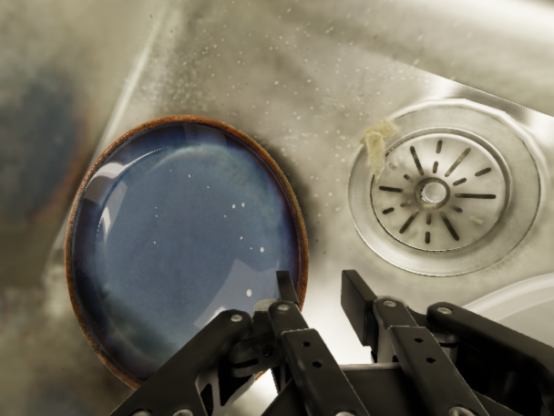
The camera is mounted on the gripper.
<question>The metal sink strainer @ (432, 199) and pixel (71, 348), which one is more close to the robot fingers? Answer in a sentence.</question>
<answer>Of the two candidates, the metal sink strainer @ (432, 199) and pixel (71, 348), the one nearest the TCP is the metal sink strainer @ (432, 199).</answer>
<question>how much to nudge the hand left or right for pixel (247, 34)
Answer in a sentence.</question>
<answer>The arm's lateral step to align the jaws with pixel (247, 34) is 3.7 cm left.</answer>
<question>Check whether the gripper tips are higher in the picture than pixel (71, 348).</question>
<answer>Yes.</answer>
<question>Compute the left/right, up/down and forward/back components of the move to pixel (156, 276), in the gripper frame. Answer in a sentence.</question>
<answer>The gripper should go 11.5 cm left, 3.4 cm down and 9.4 cm forward.</answer>
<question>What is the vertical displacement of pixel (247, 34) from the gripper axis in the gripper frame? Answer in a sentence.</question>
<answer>In the wrist view, the vertical jog that puts the tool tip in line with pixel (247, 34) is 16.3 cm up.</answer>
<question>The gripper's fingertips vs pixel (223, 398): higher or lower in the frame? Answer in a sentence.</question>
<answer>In the frame, the gripper's fingertips appear higher than pixel (223, 398).</answer>
